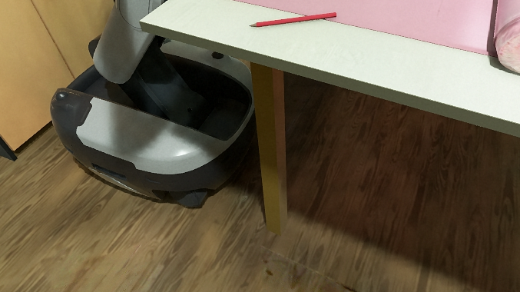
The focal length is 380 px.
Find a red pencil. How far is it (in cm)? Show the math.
Location: (300, 19)
Opposite edges: (248, 26), (336, 14)
Size in the image = √((336 − 248)² + (26 − 14)²) = 89 px
True size ≈ 15.7 cm
Depth = focal length × true size ÷ size in the image = 380 × 15.7 ÷ 89 = 67.0 cm
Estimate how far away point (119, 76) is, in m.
1.278
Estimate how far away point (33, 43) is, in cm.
155.7
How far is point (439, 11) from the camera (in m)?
0.683
